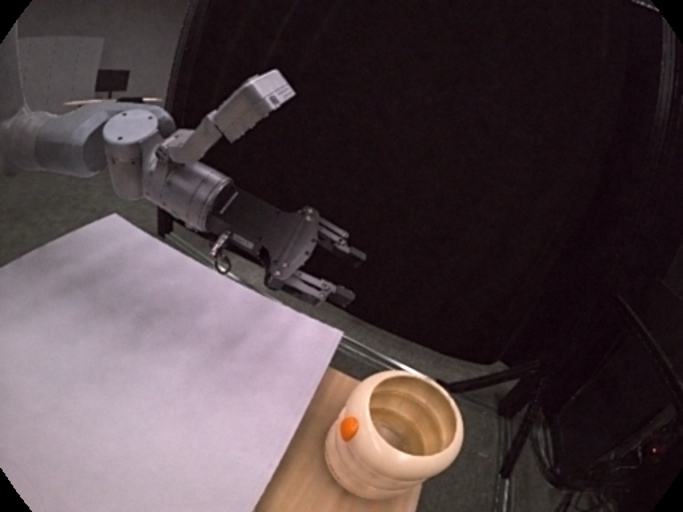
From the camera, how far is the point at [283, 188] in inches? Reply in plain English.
Depth: 44.1 inches.
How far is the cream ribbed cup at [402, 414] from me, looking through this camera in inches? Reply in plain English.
The camera is 9.8 inches from the cream ribbed cup at [402, 414].
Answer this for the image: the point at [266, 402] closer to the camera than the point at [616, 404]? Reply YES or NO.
YES.
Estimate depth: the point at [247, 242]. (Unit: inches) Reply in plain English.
Estimated at 9.3 inches.
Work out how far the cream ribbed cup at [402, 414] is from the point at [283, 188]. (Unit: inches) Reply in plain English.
About 40.4 inches apart.
